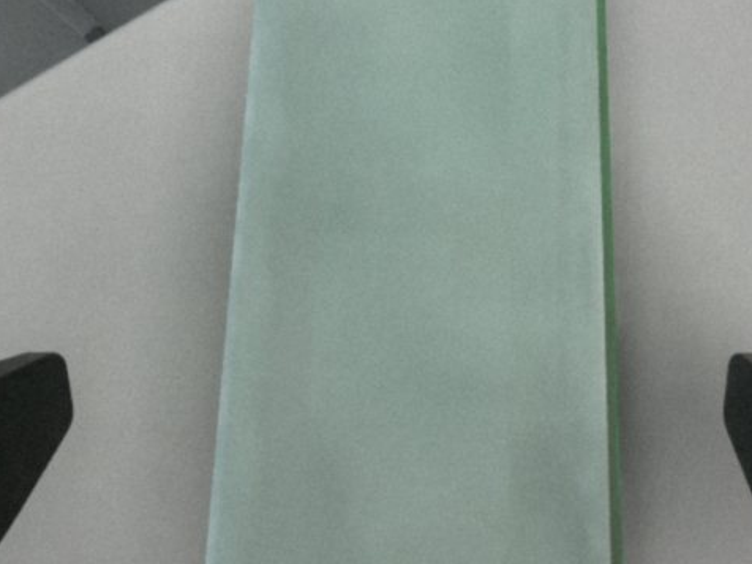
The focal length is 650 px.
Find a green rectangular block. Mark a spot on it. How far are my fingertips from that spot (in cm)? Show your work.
Where the fingertips would meet: pixel (398, 392), depth ≈ 8.6 cm
Green rectangular block: pixel (424, 493), depth ≈ 9.8 cm
Forward = object depth − fingertip depth = 9.8 − 8.6 = 1.2 cm
Right of the fingertips ≈ 0.3 cm
Down from the fingertips ≈ 1.9 cm
Total distance = √(forward² + right² + down²) = √(1.2² + 0.3² + 1.9²) = 2.3 cm
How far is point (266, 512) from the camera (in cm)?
9.8
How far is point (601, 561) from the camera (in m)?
0.101
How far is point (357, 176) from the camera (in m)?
0.108
